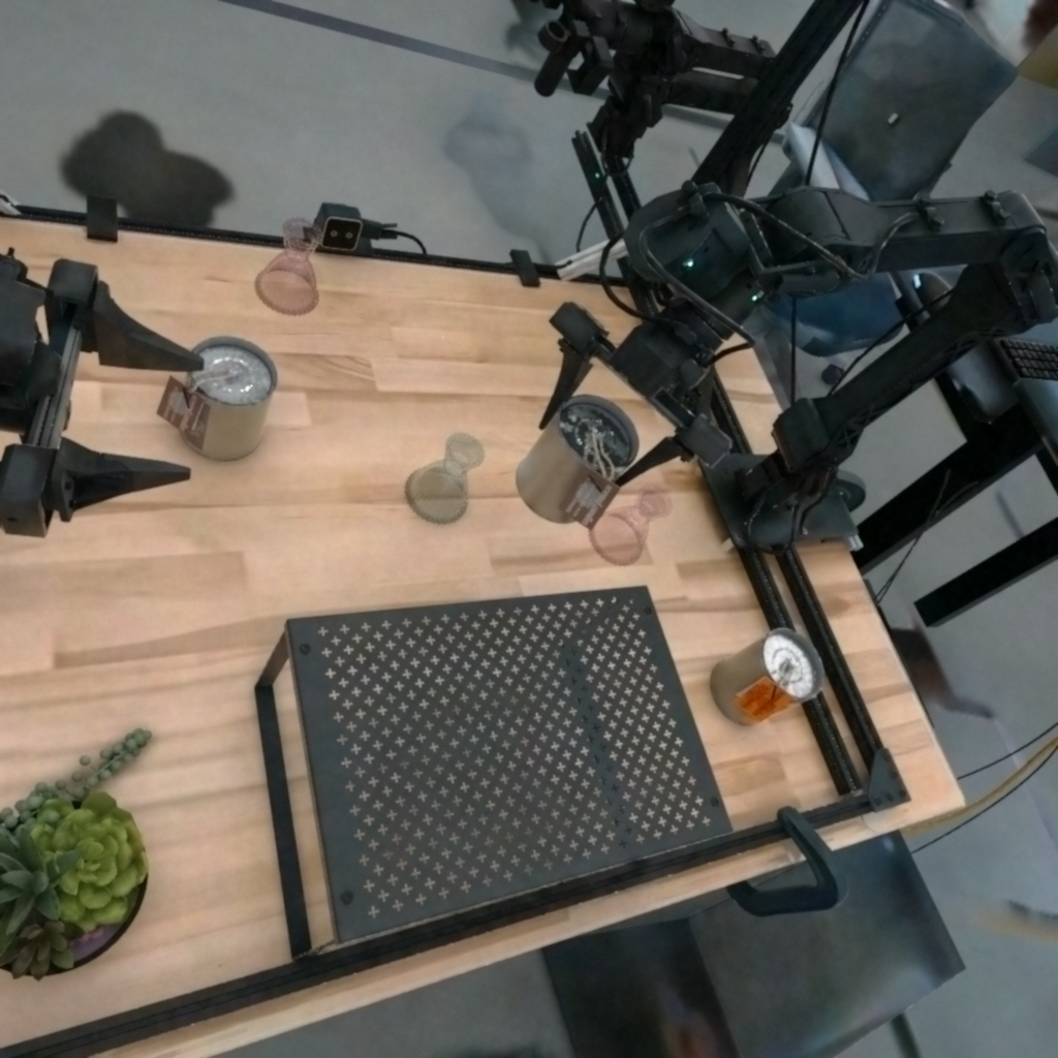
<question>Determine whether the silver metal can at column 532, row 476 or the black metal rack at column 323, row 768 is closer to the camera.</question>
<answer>The black metal rack.</answer>
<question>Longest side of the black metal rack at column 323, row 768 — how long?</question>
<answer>Roughly 35.1 cm.</answer>
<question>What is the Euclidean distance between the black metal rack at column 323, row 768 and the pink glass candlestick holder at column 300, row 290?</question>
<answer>Roughly 54.2 cm.</answer>
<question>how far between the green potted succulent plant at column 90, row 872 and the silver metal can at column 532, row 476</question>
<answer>Roughly 43.3 cm.</answer>
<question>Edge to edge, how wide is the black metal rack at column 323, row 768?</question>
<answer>Roughly 21.7 cm.</answer>
